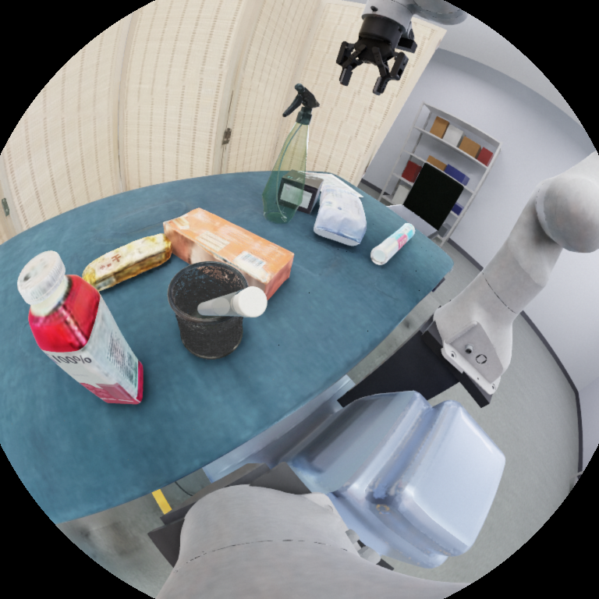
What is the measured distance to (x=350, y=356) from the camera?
0.326 metres

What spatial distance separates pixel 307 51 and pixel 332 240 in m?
1.039

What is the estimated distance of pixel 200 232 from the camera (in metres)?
0.340

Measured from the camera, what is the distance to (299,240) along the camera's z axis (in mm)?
490

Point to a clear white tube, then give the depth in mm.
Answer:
(221, 302), 172 mm

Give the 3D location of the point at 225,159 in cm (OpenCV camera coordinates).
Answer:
(-26.4, -49.7, 67.9)

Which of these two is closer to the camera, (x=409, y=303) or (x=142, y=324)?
(x=142, y=324)

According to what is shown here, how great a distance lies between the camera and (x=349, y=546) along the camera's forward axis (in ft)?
0.291

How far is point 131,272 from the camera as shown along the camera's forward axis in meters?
0.297

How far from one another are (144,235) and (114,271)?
5.66 inches

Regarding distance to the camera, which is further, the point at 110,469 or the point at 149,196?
the point at 149,196

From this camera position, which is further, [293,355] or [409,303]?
[409,303]

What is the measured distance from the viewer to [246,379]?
264 mm

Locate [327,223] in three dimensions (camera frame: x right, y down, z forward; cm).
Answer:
(6.3, -16.8, 48.5)

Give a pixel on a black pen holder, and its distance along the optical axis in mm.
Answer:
(213, 345), 245 mm

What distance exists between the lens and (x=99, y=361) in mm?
125

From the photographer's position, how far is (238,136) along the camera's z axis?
67.4cm

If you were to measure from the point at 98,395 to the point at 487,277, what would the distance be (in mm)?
568

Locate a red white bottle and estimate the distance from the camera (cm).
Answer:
(81, 330), 10.4 cm

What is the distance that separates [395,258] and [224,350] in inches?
18.96

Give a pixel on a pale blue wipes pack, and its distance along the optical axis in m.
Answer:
(331, 223), 0.484 m
